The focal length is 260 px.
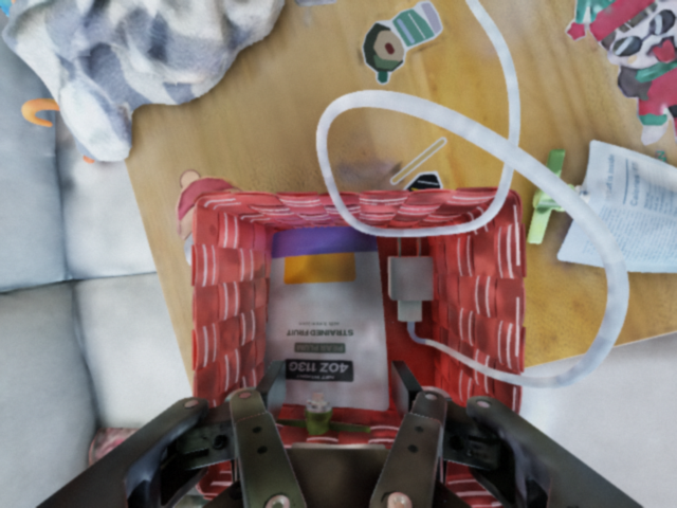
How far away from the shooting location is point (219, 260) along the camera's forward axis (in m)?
0.122

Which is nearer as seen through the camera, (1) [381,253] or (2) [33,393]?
(1) [381,253]

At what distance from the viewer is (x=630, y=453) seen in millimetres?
736

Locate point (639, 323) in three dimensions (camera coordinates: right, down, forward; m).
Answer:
(0.204, 0.047, 0.173)

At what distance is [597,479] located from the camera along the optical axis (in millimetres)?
65

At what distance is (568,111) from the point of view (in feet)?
0.579

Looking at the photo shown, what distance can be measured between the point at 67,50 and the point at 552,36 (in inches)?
12.40

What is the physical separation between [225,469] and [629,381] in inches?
42.68

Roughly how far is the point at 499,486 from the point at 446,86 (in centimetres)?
22.3

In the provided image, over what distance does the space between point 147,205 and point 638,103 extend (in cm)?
36.3

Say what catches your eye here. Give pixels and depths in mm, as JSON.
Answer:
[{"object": "white charging cable", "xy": [544, 177], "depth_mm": 52}, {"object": "fruit sachet", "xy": [333, 261], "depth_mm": 158}, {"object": "white charger", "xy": [409, 291], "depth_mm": 158}]

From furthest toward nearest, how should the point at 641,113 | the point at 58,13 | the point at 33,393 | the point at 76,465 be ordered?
1. the point at 76,465
2. the point at 33,393
3. the point at 641,113
4. the point at 58,13

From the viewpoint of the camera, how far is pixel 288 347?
159 mm

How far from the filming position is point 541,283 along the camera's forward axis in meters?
0.179

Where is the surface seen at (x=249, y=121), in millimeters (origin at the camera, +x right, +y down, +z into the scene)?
(-69, -103, 197)

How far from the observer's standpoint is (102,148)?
0.198 meters

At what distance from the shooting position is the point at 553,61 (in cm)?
17.7

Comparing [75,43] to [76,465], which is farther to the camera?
[76,465]
